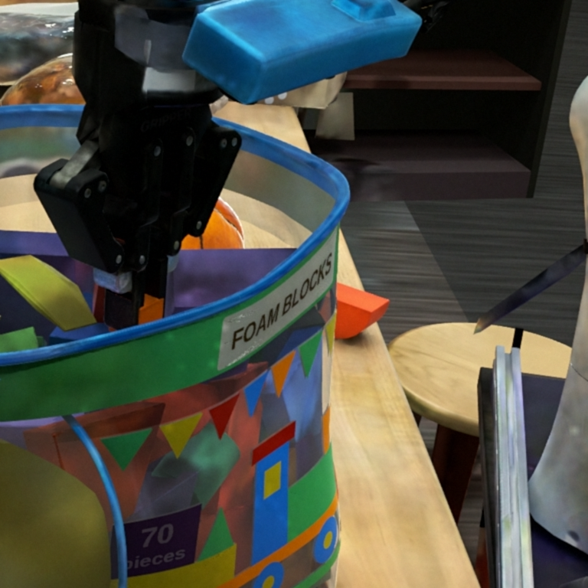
What is the distance between pixel 120,26 and the yellow block near 63,302, measured point to point? [centimeters]
19.2
How far apart are pixel 186,126 and pixel 78,226 in real space, point to point? [centimeters]
7.8
Is it pixel 276,20 or the yellow block near 63,302 that's farther from the camera?
yellow block near 63,302
Work out how far pixel 219,162 is from pixel 276,20. [centimeters]
13.7
Would you say pixel 186,126 sits under 100 centimeters away from the camera? Return a boolean.
True
